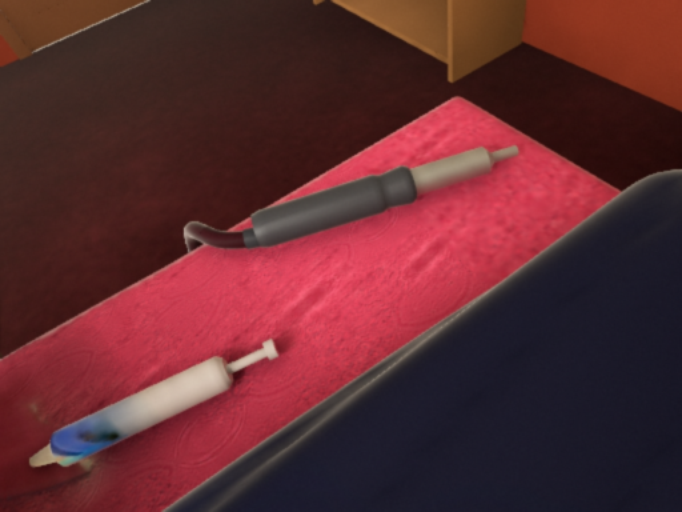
Find the depth of the hot air gun at (353, 207).
(A) 34 cm
(B) 8 cm
(C) 16 cm
A

Find the depth of the dark hose at (212, 239).
(A) 36 cm
(B) 18 cm
(C) 70 cm
A

Find the depth of the white solder pump at (207, 380).
(A) 4 cm
(B) 8 cm
(C) 15 cm
(D) 28 cm
D

Find the depth of pixel (11, 286).
(A) 572 cm
(B) 1123 cm
(C) 149 cm
(D) 292 cm
C

Find the depth of pixel (642, 346).
(A) 56 cm
(B) 30 cm
(C) 16 cm
(D) 9 cm
C

Find the depth of pixel (19, 270).
(A) 307 cm
(B) 76 cm
(C) 619 cm
(D) 153 cm
D

